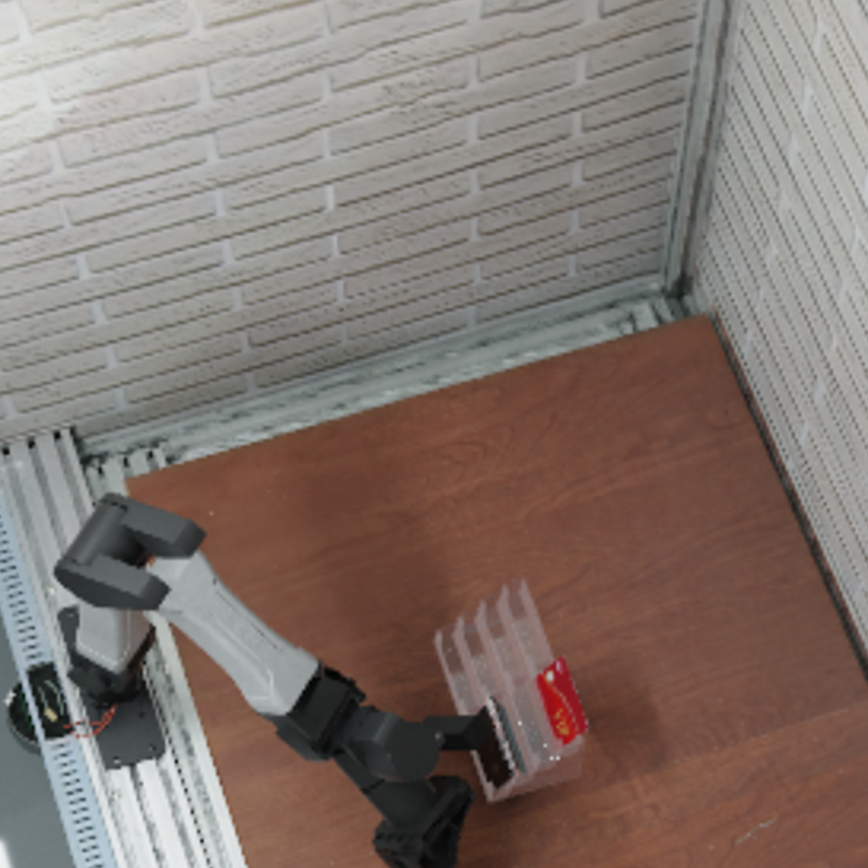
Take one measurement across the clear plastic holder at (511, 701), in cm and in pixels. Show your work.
Physical size ≈ 20.5 cm
Edges: (479, 607), (541, 788)
Size in the image = sqrt((541 - 479)^2 + (788 - 607)^2) = 191 px
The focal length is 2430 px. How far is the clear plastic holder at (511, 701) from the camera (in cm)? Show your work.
Depth = focal length * physical size / size in the image = 2430 * 20.5 / 191 = 260.8 cm
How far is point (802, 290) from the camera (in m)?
2.517
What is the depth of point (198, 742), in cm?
262.1
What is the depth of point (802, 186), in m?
2.414
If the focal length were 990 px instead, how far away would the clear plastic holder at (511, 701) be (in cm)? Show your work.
Depth = focal length * physical size / size in the image = 990 * 20.5 / 191 = 106.3 cm
